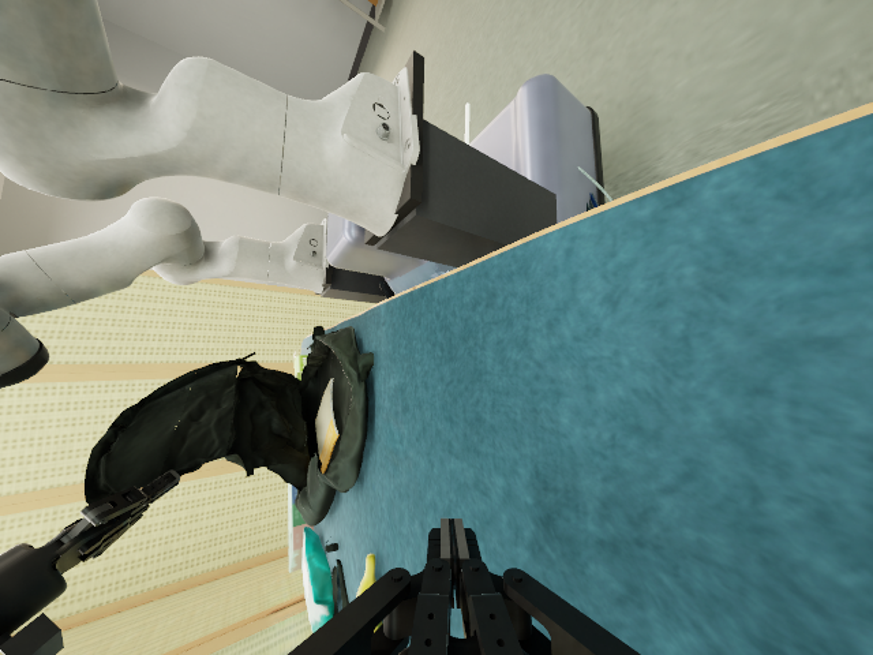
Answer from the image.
The distance separating the spot at 373,154 from the fingertips is 378 mm.
In its own frame, the gripper should go toward the spot at 493,270 by 38 mm right and 182 mm up.
Measured from the camera, the spot at 493,270 is 222 mm away.
Only counting the approach direction, the spot at 435,457 is forward of the fingertip plane by 113 mm.
